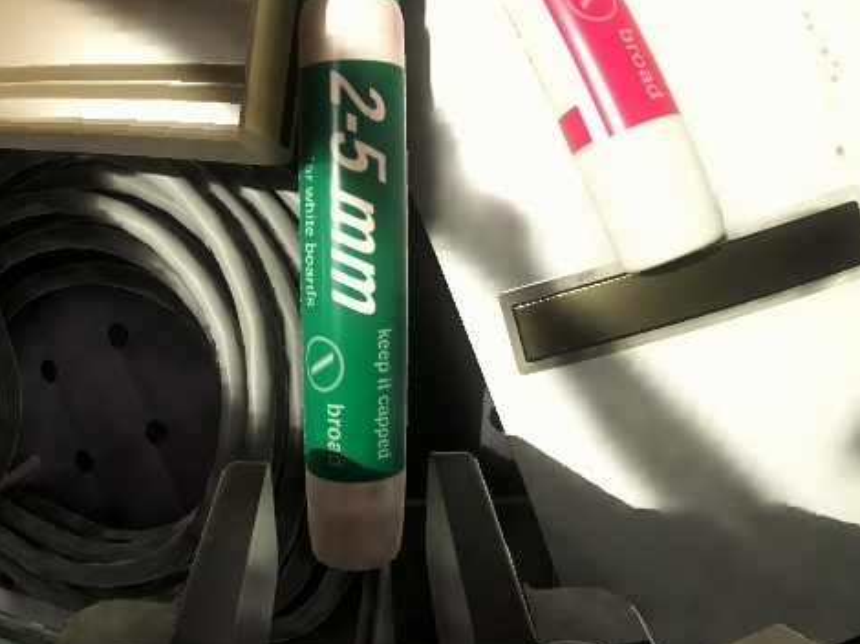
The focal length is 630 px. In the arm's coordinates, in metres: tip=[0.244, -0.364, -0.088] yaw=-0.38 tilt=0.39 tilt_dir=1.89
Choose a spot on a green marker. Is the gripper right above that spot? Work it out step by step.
Green marker: pixel (366, 94)
Where the gripper would land: (361, 505)
Gap right in the picture ≈ 0.002 m
Gap up in the picture ≈ 0.062 m
Picture right, in the arm's axes = (cos(yaw), sin(yaw)) = (cos(-0.38), sin(-0.38)) = (0.929, -0.371)
Picture up, in the arm's axes = (-sin(yaw), cos(yaw)) = (0.371, 0.929)
Move = gap right × picture right + gap up × picture up = 0.002 × (0.929, -0.371) + 0.062 × (0.371, 0.929) = (0.025, 0.057) m
Goal = tip + move = (0.244, -0.364) + (0.025, 0.057) = (0.269, -0.307) m
Distance to move = √(0.025² + 0.057²) = 0.062 m
Lined up (within 0.02 m)? 0.062 ≥ 0.02, so no
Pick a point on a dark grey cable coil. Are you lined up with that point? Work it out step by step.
Dark grey cable coil: pixel (35, 187)
Where the gripper would land: (361, 505)
Gap right in the picture ≈ -0.087 m
Gap up in the picture ≈ 0.058 m
Picture right, in the arm's axes = (cos(yaw), sin(yaw)) = (cos(-0.38), sin(-0.38)) = (0.929, -0.371)
Picture up, in the arm's axes = (-sin(yaw), cos(yaw)) = (0.371, 0.929)
Move = gap right × picture right + gap up × picture up = -0.087 × (0.929, -0.371) + 0.058 × (0.371, 0.929) = (-0.059, 0.086) m
Goal = tip + move = (0.244, -0.364) + (-0.059, 0.086) = (0.185, -0.278) m
Distance to move = √((-0.059)² + 0.086²) = 0.104 m
Lined up (within 0.02 m)? 0.104 ≥ 0.02, so no
